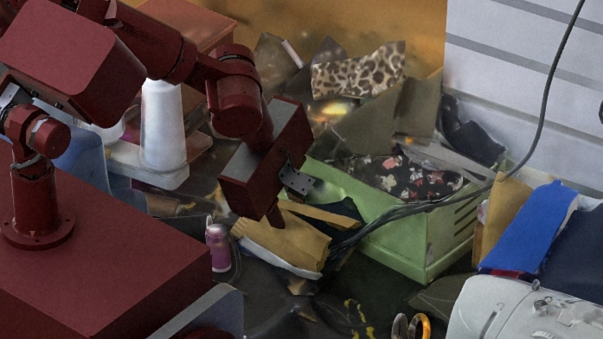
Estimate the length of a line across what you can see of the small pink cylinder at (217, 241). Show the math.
Actual size ≈ 6.4 cm
Endpoints: (215, 224), (221, 272)
Size in the image = sqrt((221 - 215)^2 + (272 - 224)^2) = 48 px
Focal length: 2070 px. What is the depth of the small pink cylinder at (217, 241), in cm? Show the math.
Depth = focal length * actual size / size in the image = 2070 * 6.4 / 48 = 276.0 cm
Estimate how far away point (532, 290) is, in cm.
221.9
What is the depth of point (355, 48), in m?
2.921
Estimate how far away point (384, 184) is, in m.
2.674
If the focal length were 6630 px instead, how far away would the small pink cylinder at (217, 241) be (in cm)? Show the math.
Depth = focal length * actual size / size in the image = 6630 * 6.4 / 48 = 884.0 cm
